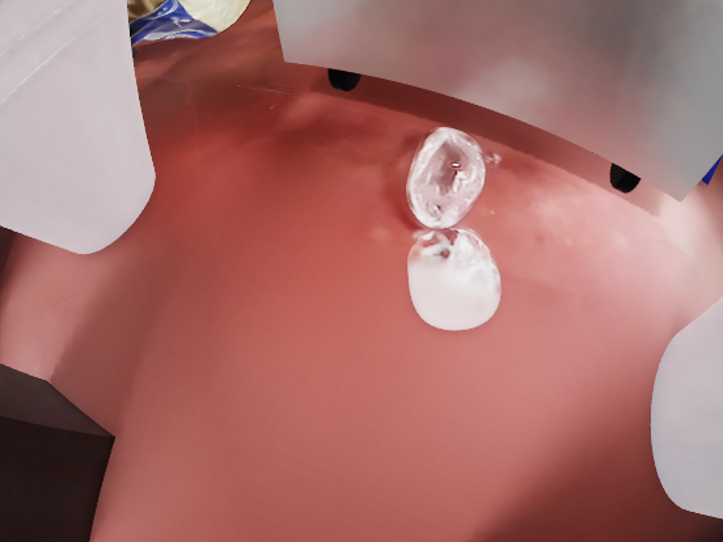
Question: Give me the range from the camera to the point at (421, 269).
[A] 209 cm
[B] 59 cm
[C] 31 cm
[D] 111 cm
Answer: [C]

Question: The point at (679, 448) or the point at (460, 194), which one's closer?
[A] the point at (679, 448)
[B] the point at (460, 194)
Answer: [A]

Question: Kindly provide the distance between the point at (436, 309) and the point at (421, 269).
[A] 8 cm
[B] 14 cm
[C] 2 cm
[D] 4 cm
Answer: [D]

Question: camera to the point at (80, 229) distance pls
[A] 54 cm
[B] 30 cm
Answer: [B]

